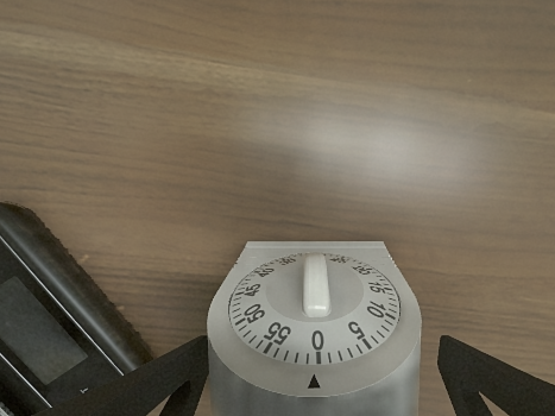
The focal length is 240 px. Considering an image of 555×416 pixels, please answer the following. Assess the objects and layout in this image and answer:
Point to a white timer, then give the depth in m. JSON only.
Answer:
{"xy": [300, 336], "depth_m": 0.070}

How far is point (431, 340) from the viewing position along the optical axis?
133 mm

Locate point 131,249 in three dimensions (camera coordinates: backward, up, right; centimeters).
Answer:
(-15.7, -2.4, -8.1)

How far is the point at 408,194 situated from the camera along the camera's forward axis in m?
0.125

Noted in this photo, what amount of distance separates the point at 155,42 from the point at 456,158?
0.561ft

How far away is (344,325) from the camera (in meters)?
0.071

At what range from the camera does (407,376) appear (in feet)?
0.198

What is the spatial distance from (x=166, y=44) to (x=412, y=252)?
17.4cm

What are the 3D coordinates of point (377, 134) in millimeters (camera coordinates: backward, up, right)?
(-125, 40, 56)

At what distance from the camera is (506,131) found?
0.367 ft

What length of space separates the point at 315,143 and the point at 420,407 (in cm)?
18.1

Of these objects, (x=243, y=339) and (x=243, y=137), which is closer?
(x=243, y=339)

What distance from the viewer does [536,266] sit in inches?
4.58

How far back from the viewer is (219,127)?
139 millimetres

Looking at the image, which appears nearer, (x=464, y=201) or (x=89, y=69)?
(x=464, y=201)

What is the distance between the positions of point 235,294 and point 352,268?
0.160 ft

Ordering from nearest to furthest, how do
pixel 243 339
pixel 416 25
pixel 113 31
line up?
pixel 243 339 → pixel 416 25 → pixel 113 31

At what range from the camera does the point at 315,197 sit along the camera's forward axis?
0.442ft
